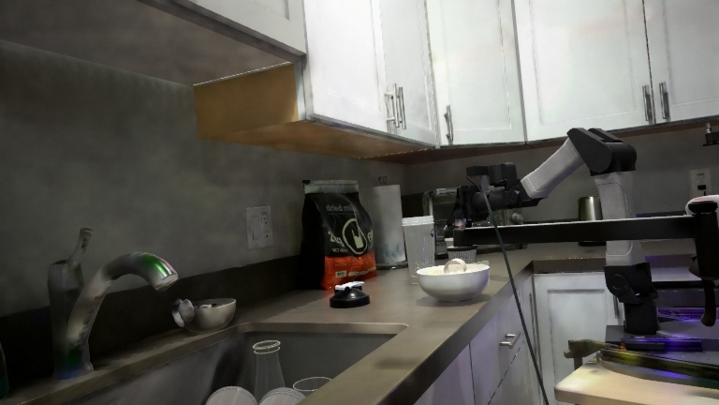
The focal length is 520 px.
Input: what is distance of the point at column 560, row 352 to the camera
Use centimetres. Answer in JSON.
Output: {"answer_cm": 178}
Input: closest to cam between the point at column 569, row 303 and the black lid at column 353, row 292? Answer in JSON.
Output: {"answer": "black lid at column 353, row 292"}
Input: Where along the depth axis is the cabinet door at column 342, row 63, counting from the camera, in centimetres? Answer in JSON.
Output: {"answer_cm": 132}
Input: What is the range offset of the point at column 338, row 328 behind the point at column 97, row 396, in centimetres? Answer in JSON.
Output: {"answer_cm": 24}
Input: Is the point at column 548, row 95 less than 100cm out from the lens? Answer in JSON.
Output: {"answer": false}
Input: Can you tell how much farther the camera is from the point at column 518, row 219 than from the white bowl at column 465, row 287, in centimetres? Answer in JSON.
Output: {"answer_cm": 104}
